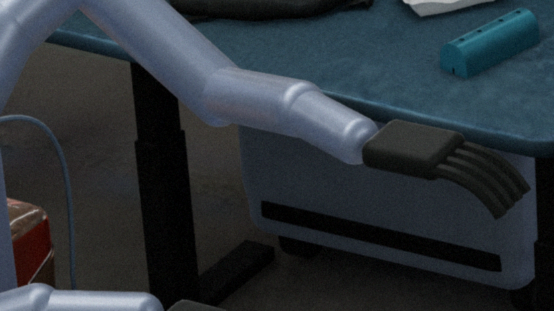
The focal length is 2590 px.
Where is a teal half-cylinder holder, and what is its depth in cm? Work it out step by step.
Location: (497, 32)
Opposite edges: (479, 26), (498, 63)
Size in pixels = √((498 - 479)² + (63 - 26)²) = 42 px
Physical size ≈ 6.4 cm
Distance from the camera = focal length × physical size / size in pixels = 2590 × 6.4 / 42 = 394.7 cm
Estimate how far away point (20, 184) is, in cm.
544.8
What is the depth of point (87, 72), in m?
5.93
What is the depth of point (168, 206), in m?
4.75
